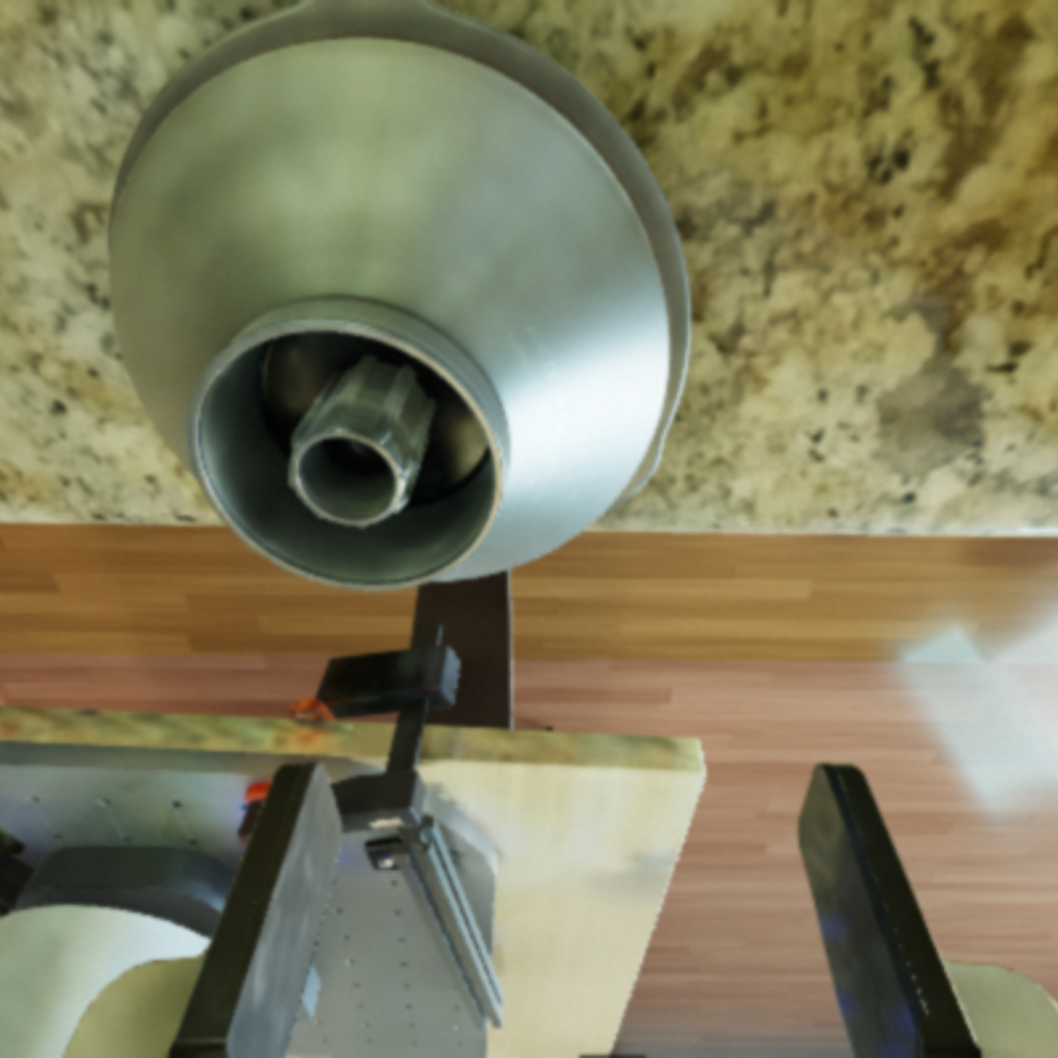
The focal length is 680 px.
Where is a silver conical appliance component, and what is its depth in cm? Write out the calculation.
Location: (395, 363)
Opposite edges: (165, 441), (626, 133)
Size in pixels = sqrt((626 - 165)^2 + (441 - 133)^2) = 554 px
Physical size ≈ 11.8 cm
Depth = focal length * physical size / size in pixels = 680 * 11.8 / 554 = 14.5 cm
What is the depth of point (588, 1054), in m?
0.672
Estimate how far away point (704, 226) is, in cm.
17.7
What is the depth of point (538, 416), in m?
0.132
